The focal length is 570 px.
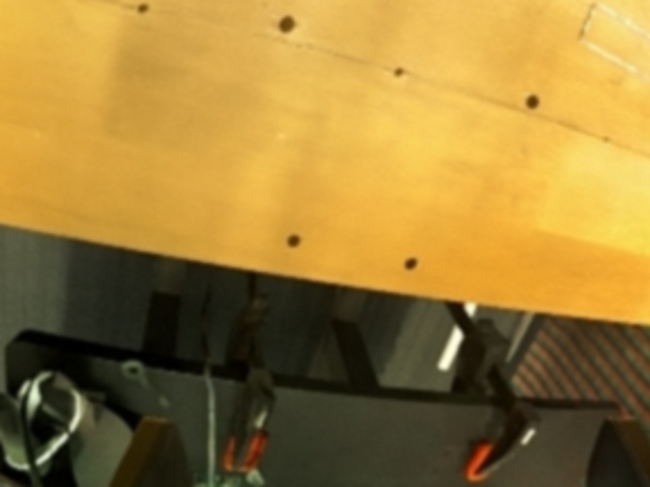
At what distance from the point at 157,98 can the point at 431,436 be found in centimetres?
37.0

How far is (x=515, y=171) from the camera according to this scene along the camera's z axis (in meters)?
0.35

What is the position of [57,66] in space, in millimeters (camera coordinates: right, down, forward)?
(-148, -95, 277)

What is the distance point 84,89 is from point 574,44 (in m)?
0.29

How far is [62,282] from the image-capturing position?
1.28 metres

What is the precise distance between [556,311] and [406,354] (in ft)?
3.83

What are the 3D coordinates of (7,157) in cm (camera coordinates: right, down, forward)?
(-18.8, -4.8, 29.5)

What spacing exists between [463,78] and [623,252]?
0.20 m

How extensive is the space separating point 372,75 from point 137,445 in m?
0.26

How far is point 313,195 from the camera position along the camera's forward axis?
33.8cm

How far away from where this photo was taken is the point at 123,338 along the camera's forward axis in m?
1.39

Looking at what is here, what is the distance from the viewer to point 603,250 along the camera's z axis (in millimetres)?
396

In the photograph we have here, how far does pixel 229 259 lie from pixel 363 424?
206 mm

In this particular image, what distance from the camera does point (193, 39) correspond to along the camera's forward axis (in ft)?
0.93

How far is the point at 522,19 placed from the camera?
0.30 m

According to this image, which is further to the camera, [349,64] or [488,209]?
[488,209]

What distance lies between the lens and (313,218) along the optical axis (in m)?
0.34

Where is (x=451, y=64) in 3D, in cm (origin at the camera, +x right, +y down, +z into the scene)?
(7.3, -10.4, 31.1)

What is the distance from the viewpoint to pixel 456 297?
0.39m
